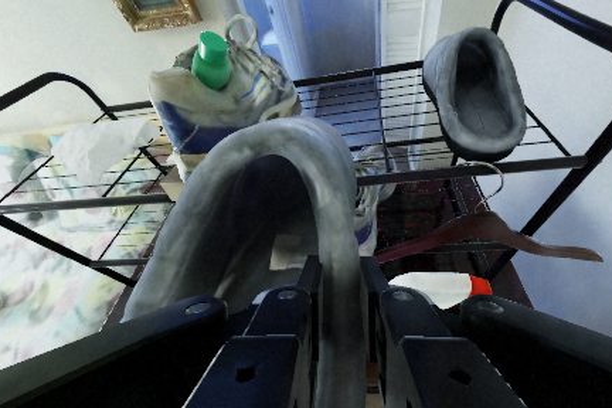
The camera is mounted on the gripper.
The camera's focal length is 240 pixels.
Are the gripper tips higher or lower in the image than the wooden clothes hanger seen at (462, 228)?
The gripper tips are lower in the image.
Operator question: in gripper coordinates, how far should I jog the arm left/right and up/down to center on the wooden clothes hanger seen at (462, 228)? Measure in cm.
The in-plane displacement from the gripper axis to the wooden clothes hanger seen at (462, 228) amounts to 16.0 cm right and 1.6 cm down.
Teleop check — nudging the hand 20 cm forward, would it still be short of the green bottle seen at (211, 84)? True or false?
false
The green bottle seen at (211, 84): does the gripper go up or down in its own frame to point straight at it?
In the gripper's frame, pointing straight at the green bottle seen at (211, 84) requires the gripper to move up.
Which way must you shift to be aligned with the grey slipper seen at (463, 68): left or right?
The lateral correction needed for the grey slipper seen at (463, 68) is to the right.
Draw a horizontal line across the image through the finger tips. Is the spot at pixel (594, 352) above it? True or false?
False.
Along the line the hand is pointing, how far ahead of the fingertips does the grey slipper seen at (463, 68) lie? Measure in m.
In the gripper's forward direction, the gap from the tips to the grey slipper seen at (463, 68) measures 0.274 m.
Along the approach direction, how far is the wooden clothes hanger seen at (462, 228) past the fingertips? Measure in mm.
The gripper's remaining advance to be level with the wooden clothes hanger seen at (462, 228) is 203 mm.
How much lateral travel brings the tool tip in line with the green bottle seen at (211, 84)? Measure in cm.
The side offset from the fingertips to the green bottle seen at (211, 84) works out to 11.8 cm left.
